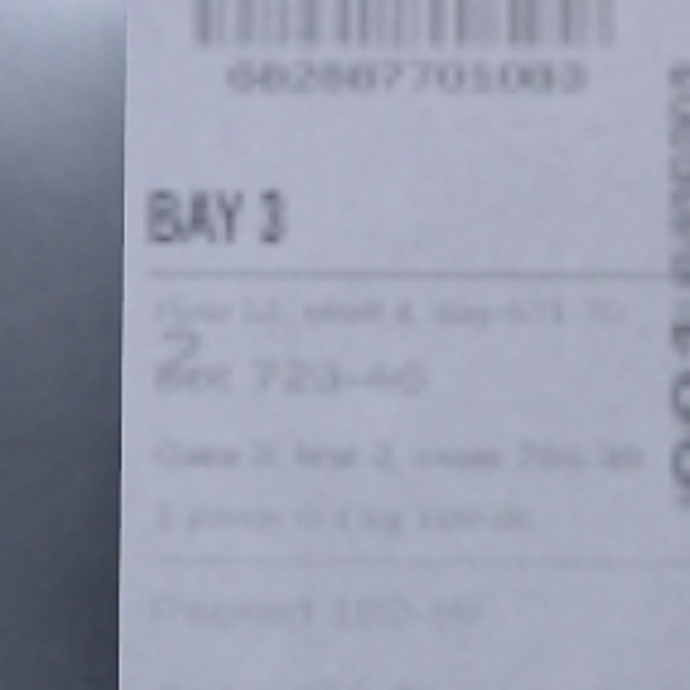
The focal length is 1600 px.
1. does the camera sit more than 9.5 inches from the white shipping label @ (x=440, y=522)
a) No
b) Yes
a) No
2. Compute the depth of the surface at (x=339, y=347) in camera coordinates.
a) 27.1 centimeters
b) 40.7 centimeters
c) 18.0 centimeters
c) 18.0 centimeters
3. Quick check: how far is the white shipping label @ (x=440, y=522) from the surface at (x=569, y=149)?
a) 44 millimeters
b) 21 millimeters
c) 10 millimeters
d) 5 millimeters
a) 44 millimeters
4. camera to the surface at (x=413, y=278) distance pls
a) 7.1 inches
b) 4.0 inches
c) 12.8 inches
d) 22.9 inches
a) 7.1 inches
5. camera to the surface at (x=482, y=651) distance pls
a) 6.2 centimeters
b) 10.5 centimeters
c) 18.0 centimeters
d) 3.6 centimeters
c) 18.0 centimeters
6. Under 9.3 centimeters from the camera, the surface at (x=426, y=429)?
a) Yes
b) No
b) No
